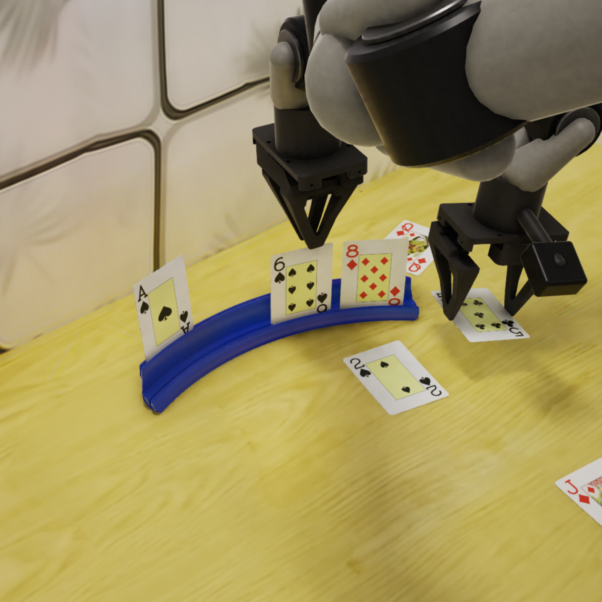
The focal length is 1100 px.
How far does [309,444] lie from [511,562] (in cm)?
19.8

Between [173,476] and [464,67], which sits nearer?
[464,67]

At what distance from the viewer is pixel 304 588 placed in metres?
0.816

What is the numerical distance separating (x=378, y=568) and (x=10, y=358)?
0.407 m

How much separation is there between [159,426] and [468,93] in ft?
1.745

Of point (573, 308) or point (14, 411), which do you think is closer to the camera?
point (14, 411)

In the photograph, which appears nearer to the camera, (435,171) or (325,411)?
(325,411)

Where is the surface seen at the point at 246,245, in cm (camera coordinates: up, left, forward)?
(6.0, 5.9, 117.9)

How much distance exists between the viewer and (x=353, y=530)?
2.829 ft

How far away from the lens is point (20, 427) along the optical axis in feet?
3.111

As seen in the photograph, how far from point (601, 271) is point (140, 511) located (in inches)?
22.06

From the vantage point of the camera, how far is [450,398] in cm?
98.9

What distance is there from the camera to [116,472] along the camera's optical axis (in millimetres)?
907

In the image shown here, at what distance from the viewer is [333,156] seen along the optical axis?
92.6 centimetres

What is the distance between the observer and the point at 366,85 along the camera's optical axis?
1.722ft

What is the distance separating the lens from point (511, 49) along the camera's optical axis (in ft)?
1.587

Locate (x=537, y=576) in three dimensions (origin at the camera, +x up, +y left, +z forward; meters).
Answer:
(-0.209, -0.179, 0.830)
